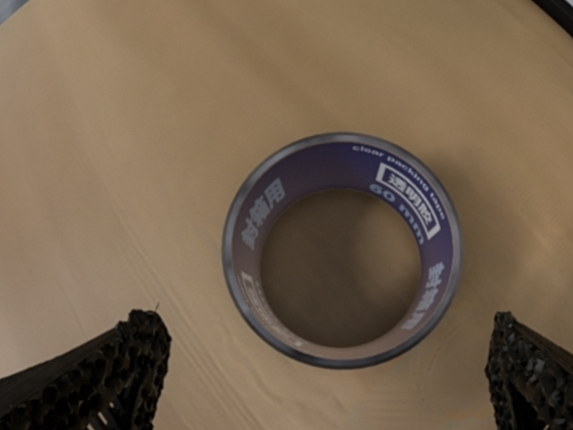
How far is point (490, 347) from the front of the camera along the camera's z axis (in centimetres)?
8.9

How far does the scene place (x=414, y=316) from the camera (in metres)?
0.143

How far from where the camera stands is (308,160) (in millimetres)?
150

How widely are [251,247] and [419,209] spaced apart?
73mm

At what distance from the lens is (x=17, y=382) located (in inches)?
2.17

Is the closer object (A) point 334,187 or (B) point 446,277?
(B) point 446,277

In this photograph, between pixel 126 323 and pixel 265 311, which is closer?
pixel 126 323

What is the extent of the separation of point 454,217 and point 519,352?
0.061 m

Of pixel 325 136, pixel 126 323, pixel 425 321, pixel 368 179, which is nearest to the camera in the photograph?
pixel 126 323

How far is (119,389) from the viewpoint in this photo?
77 mm

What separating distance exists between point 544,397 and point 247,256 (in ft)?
0.392

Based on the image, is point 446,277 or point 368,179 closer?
point 446,277

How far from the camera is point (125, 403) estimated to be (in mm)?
85

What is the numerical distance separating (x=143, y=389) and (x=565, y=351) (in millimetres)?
101

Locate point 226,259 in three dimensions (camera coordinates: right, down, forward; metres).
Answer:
(-0.021, 0.015, 0.129)

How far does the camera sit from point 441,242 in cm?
13.7

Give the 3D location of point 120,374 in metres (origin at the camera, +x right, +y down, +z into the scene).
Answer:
(-0.040, 0.038, 0.081)

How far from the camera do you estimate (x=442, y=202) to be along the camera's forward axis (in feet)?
0.414

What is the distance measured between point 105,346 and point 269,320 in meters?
0.077

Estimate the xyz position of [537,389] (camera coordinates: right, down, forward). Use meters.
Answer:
(0.050, 0.037, 0.061)

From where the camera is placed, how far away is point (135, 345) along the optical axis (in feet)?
0.284

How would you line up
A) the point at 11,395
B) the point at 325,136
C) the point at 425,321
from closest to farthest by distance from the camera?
the point at 11,395 → the point at 425,321 → the point at 325,136

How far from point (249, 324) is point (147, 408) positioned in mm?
45
